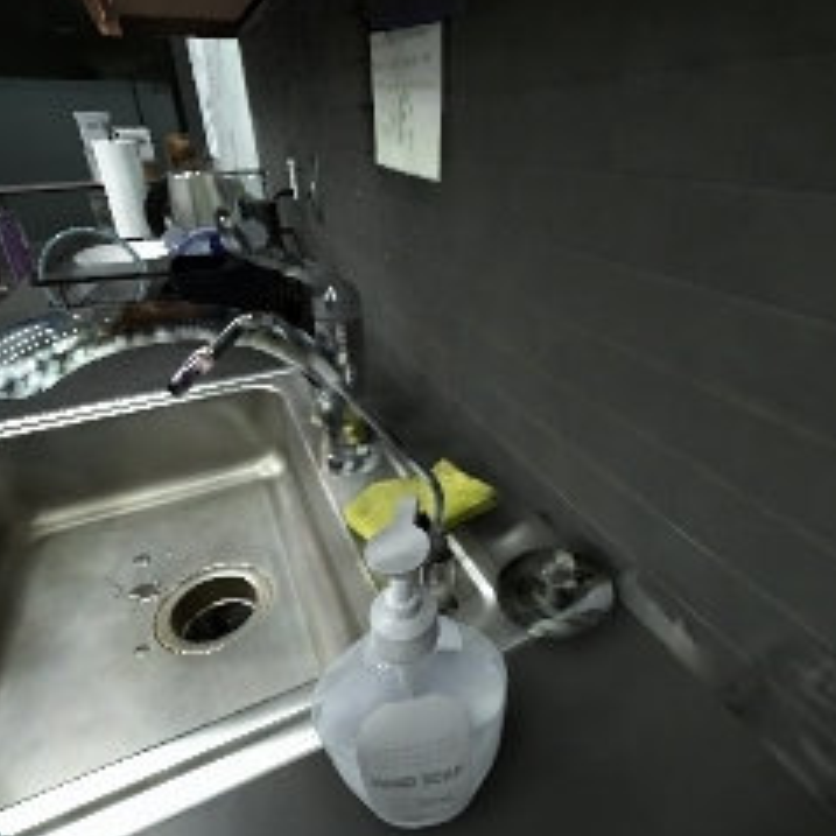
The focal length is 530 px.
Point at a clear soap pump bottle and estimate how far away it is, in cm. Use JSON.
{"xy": [442, 708], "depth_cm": 22.5}
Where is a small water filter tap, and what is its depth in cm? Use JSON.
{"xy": [438, 564], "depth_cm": 36.3}
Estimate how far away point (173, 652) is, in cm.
51.2
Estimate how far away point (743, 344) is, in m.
0.255
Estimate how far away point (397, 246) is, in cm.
64.0
